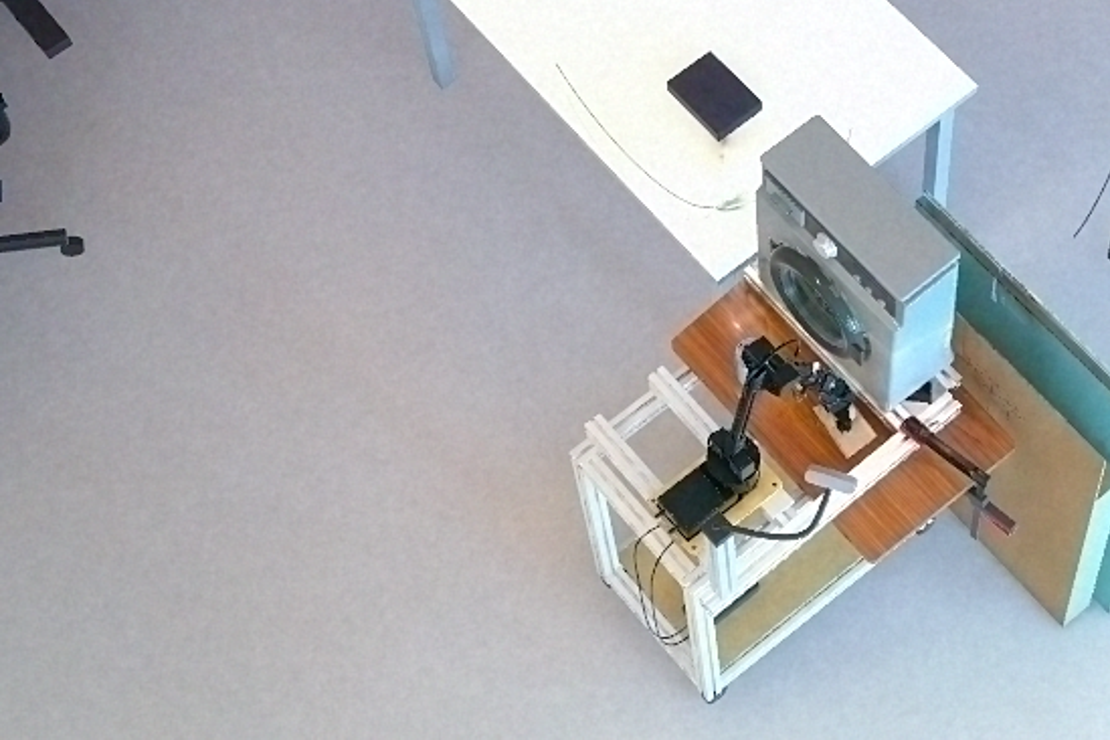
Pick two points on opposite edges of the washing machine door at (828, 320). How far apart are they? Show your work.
Physical size ~ 27.6 cm
Edge pixels: (770, 247), (863, 363)
Apparent size = sqrt((863 - 770)**2 + (363 - 247)**2) = 149 px
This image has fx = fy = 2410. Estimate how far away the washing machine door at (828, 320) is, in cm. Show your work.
Depth = focal length * physical size / apparent size = 2410 * 27.6 / 149 = 446.4 cm
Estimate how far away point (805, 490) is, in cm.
452.7
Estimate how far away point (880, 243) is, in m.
4.214
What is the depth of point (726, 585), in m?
4.338
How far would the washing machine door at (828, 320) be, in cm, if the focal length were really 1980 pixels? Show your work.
Depth = focal length * physical size / apparent size = 1980 * 27.6 / 149 = 366.8 cm
